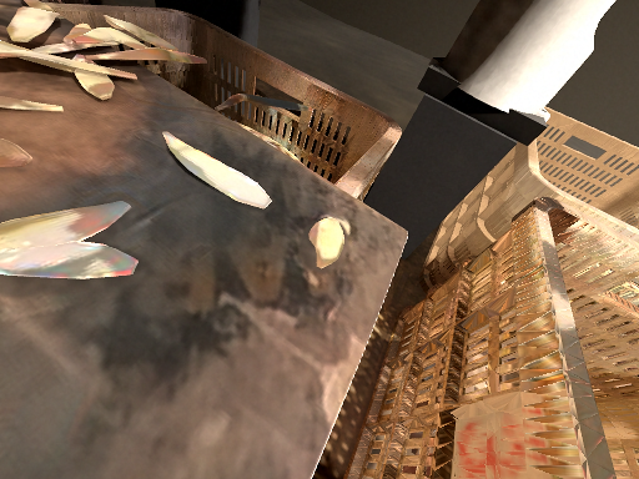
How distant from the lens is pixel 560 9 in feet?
0.862

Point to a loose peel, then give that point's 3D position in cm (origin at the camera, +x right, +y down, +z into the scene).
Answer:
(45, 237), at (-9.3, -0.1, 8.5)

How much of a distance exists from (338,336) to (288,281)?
3.0cm

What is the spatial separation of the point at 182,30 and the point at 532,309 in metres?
0.515

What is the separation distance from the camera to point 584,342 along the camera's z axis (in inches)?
13.15

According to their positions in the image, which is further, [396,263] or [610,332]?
[610,332]

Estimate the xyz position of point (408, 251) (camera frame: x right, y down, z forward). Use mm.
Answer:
(188, 25, 524)

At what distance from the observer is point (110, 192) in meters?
0.109

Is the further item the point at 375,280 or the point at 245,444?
the point at 375,280

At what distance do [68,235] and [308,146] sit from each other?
33.1 cm

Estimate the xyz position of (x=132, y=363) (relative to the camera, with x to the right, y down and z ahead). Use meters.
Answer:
(-0.056, 0.037, 0.075)

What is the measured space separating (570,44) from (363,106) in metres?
0.240

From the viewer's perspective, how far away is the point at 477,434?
17.6 centimetres

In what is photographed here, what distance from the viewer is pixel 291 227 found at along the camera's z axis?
0.413 ft

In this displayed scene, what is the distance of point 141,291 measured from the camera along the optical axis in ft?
0.289

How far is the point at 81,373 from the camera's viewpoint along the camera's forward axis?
0.070 metres

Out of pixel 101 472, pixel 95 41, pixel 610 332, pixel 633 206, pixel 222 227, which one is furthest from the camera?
pixel 633 206

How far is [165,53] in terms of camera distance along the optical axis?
0.185 meters
